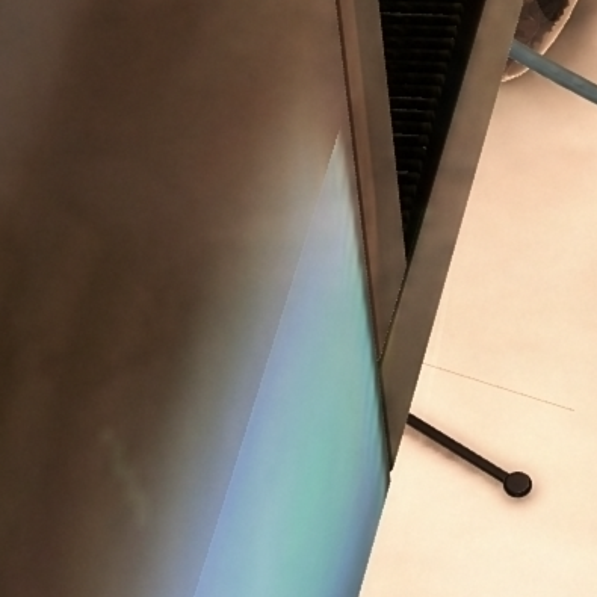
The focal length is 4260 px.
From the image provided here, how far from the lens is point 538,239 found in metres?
2.15

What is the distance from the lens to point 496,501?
204.2 cm

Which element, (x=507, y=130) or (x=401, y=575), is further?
(x=507, y=130)

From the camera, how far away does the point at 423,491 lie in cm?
205.0

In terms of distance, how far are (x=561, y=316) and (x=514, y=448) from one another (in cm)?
8.6

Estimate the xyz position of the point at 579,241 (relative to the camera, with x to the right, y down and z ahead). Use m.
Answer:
(0.142, -0.029, 2.147)

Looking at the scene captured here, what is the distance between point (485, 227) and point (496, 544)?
0.669 feet

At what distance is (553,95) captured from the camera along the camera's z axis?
7.268 feet

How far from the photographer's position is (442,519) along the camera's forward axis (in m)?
2.04

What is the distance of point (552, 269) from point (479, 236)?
0.144 feet

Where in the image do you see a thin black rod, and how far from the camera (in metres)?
(519, 484), 2.041 metres

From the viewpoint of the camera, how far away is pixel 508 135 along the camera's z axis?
220.0cm

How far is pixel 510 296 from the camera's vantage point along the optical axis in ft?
6.98

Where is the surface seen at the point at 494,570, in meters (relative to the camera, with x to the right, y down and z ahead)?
(0.093, 0.129, 2.014)

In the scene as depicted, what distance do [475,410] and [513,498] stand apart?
5.9cm

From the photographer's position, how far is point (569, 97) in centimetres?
221.4
